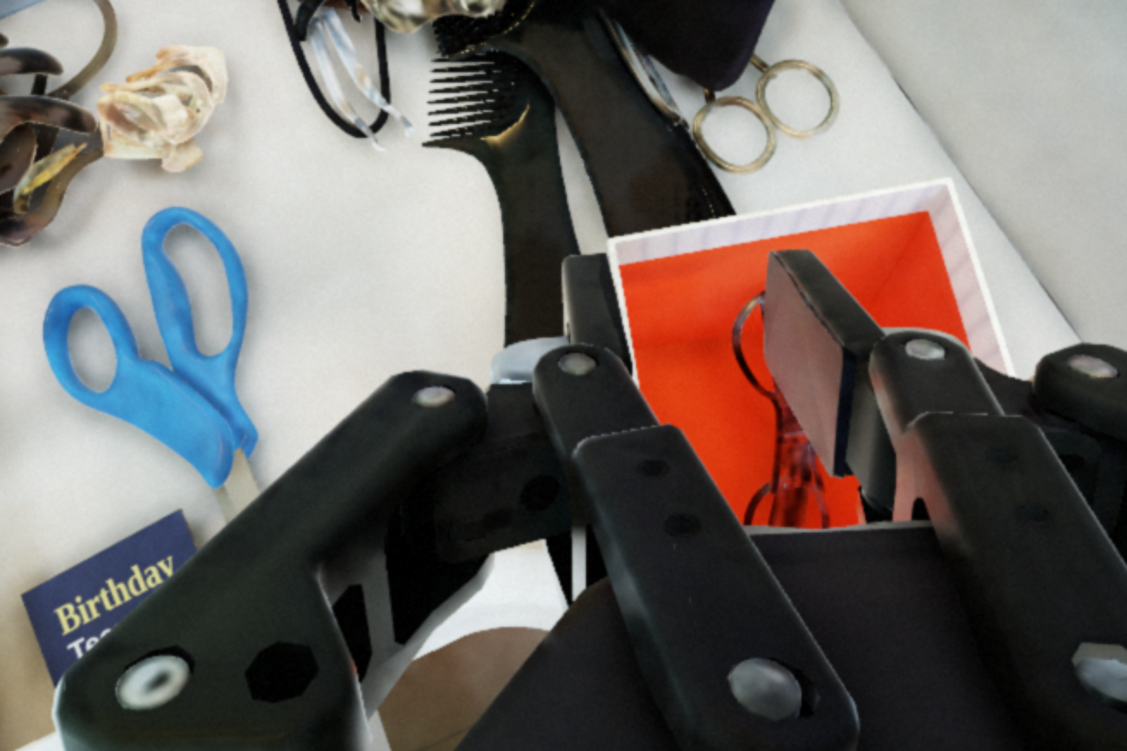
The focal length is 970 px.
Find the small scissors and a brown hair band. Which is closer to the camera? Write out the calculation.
Small scissors: at (767, 71), depth ≈ 31.2 cm
Brown hair band: at (109, 24), depth ≈ 35.1 cm
Compare the depths: 31.2 < 35.1
Answer: small scissors
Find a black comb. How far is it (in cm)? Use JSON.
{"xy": [635, 192], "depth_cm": 29.7}
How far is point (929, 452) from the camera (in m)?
0.10
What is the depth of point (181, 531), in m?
0.28
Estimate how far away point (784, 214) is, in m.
0.20
